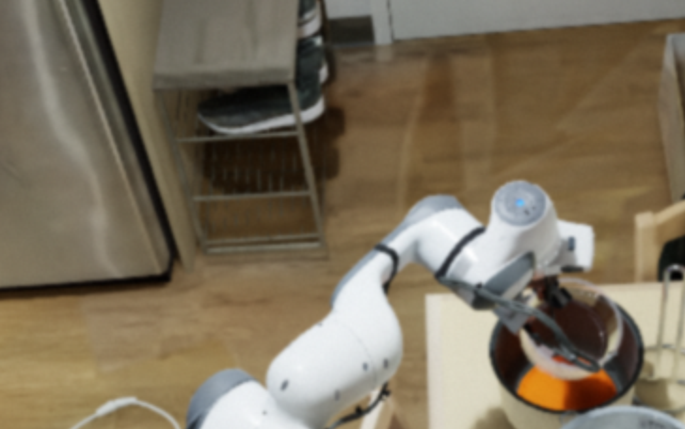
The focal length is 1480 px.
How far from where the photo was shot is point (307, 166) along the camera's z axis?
11.327ft

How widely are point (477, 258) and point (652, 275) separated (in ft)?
2.357

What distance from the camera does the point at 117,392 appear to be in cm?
348.7

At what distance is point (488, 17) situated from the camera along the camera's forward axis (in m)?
4.054

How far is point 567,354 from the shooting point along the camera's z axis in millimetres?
2074

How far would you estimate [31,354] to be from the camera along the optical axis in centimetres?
358.5

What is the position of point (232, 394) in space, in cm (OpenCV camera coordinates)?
(-13.8, 22.5, 185.1)

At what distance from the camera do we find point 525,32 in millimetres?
4098

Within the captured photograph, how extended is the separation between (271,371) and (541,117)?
220.4 cm

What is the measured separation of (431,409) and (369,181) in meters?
1.419

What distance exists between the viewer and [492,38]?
4099mm

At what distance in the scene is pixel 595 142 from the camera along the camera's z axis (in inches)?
150.26

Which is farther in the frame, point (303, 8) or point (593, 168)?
point (593, 168)

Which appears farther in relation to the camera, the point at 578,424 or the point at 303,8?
the point at 303,8

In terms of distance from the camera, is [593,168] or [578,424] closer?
[578,424]

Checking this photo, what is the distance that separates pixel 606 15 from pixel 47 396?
1800 millimetres

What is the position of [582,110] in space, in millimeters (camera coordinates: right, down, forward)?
(627, -273, 3892)
